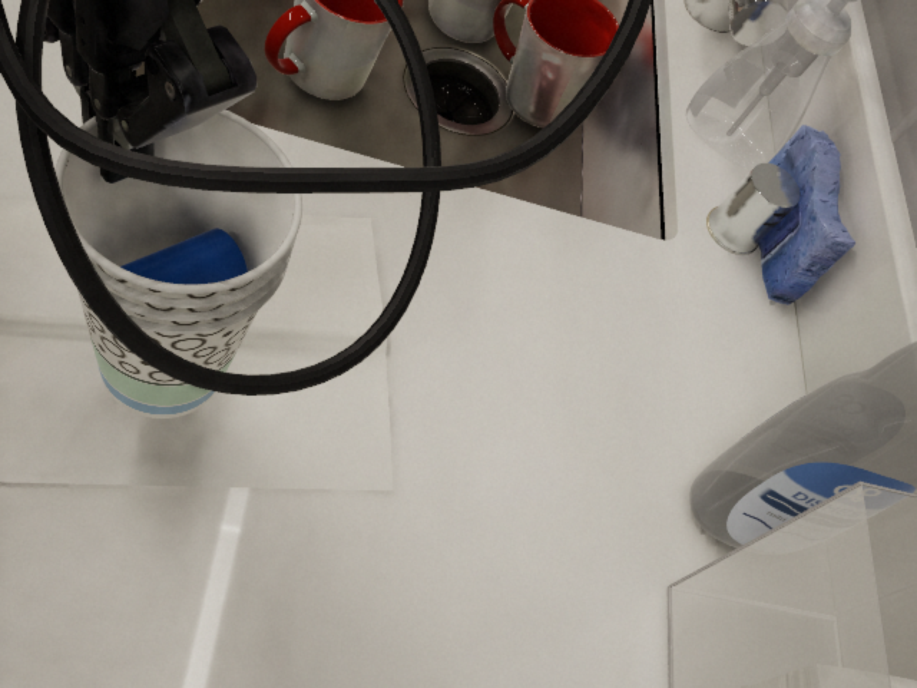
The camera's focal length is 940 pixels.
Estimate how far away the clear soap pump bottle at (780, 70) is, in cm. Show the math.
True size ≈ 6.0 cm
Endpoints: (751, 44), (812, 99)
Apparent size = sqrt((812 - 751)^2 + (99 - 44)^2) = 82 px
Distance from the camera = focal length * true size / apparent size = 940 * 6.0 / 82 = 68.8 cm
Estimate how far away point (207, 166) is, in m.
0.165
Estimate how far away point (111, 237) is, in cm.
40.5
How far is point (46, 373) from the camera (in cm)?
48.4
